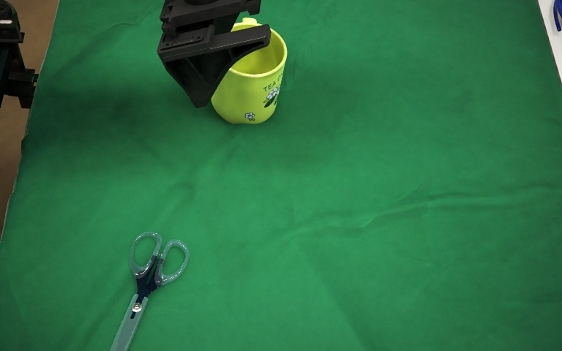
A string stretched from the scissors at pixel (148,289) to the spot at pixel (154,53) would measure 33.1 centimetres.
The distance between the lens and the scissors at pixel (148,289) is 71.5 centimetres.
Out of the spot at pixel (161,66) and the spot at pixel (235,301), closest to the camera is the spot at pixel (235,301).
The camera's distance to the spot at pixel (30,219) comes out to 74.3 centimetres.
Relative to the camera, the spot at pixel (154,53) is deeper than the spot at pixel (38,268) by 18.0 centimetres.
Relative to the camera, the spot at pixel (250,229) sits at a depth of 77.5 centimetres.
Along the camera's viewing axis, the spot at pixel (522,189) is 85.1 centimetres out.
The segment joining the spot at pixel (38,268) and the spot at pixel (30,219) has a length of 6.1 centimetres.
